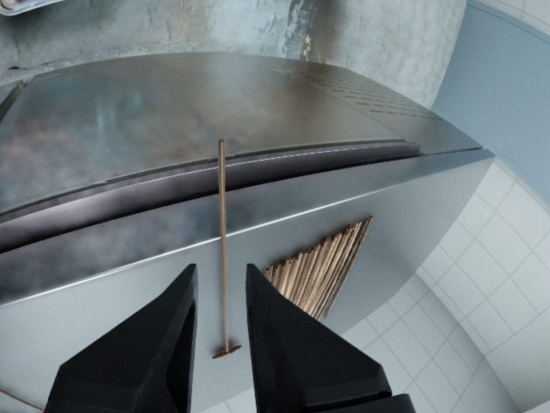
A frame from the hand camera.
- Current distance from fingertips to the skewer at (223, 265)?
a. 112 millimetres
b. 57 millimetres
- b
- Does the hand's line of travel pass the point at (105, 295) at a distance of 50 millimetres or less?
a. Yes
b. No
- b
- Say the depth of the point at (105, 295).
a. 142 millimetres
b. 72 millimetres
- a
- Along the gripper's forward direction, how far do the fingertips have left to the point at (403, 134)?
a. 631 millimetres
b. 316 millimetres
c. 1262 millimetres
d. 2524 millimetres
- b
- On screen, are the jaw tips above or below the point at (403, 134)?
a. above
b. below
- b
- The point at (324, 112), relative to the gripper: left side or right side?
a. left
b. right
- b
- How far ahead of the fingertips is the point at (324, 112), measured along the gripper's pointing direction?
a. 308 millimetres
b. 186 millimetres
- a
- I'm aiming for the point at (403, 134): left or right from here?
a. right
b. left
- a
